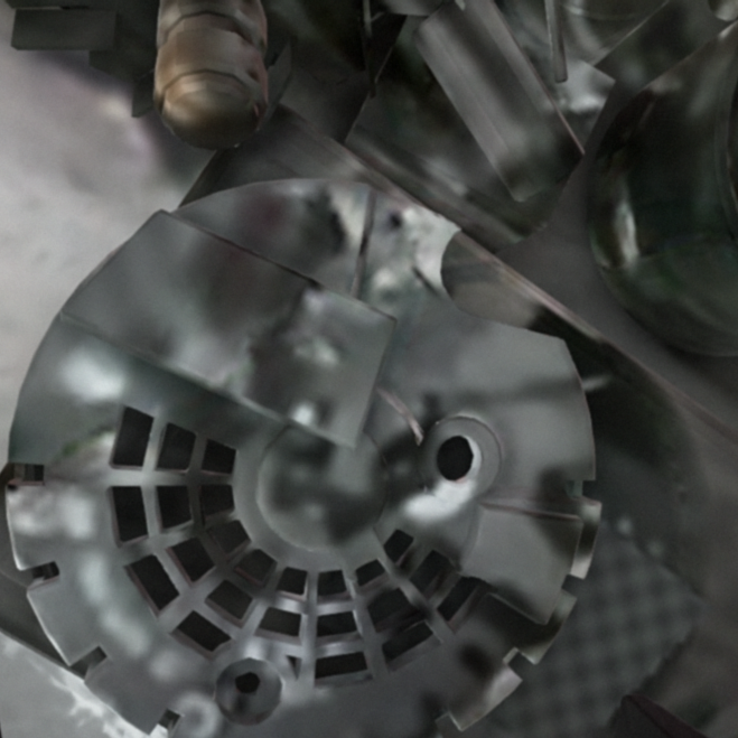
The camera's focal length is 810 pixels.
Sideways, where's pixel x=564, y=543 compared to the fingertips? (Unit: cm) right by 4.6 centimetres
the depth at the vented cover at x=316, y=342? (Unit: cm) 13.6 centimetres
How far must I push the gripper forward so the fingertips line up with pixel x=2, y=375? (Unit: cm) 10.8 centimetres
Estimate how much forward motion is left before the fingertips draw level with pixel x=165, y=541. (Unit: cm) 3.5 centimetres
Please tell me how far I should go up or down in the tool frame to center on the vented cover. (Unit: cm) up by 4.2 centimetres
